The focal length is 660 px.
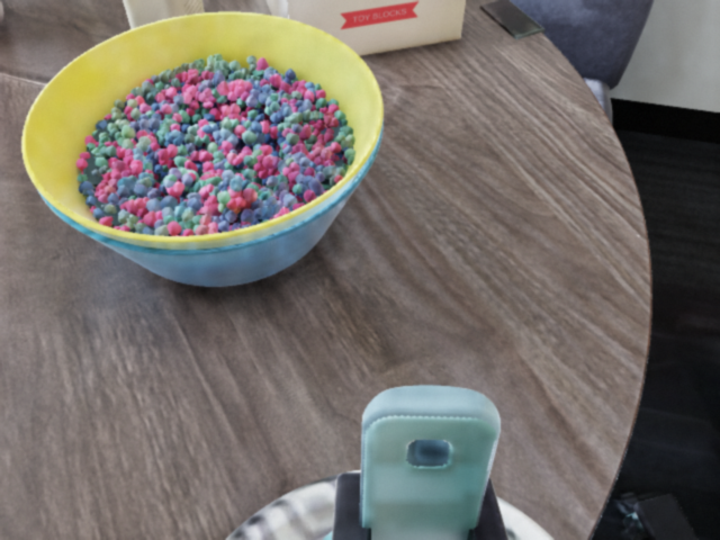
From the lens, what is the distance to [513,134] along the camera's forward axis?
429 mm

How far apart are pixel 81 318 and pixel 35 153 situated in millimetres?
85

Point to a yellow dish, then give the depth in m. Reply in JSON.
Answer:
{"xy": [150, 52], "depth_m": 0.376}

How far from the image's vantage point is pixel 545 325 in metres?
0.336

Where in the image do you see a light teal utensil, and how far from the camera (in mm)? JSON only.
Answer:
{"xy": [417, 478], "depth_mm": 110}

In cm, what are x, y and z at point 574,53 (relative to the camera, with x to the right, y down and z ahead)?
(50.4, -50.9, 154.2)

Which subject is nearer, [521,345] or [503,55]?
[521,345]

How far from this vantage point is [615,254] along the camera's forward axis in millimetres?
366

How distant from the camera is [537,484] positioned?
285 mm

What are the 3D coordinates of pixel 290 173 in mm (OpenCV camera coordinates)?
(-35, -49, 331)

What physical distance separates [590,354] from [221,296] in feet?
0.626

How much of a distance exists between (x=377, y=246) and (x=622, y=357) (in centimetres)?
14.0

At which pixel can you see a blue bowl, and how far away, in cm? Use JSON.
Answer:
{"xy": [257, 266], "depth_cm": 31.5}

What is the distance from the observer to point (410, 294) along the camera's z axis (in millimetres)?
348

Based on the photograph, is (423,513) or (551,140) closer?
(423,513)

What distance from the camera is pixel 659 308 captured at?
158.6cm

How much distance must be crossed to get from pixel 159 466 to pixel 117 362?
6.0 cm

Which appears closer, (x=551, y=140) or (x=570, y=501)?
(x=570, y=501)

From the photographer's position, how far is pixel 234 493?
0.282 meters

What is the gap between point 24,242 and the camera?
0.370 m
